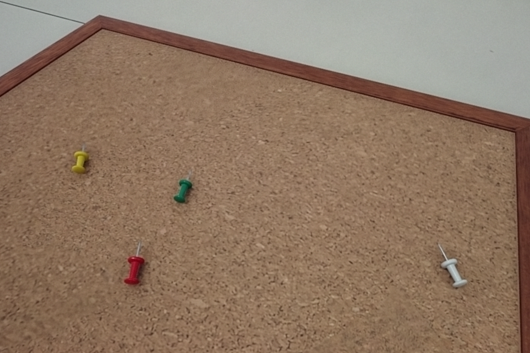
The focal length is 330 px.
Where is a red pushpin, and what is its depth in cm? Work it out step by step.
Location: (135, 260)
Edges: (130, 284), (141, 241)
Span in the image = sqrt((141 - 130)**2 + (284 - 241)**2) = 44 px
Physical span ~ 2.3 cm
Depth = focal length * physical span / span in the image = 330 * 2.3 / 44 = 17.2 cm
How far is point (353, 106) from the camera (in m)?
0.248
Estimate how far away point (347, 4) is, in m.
0.377
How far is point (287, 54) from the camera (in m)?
0.313
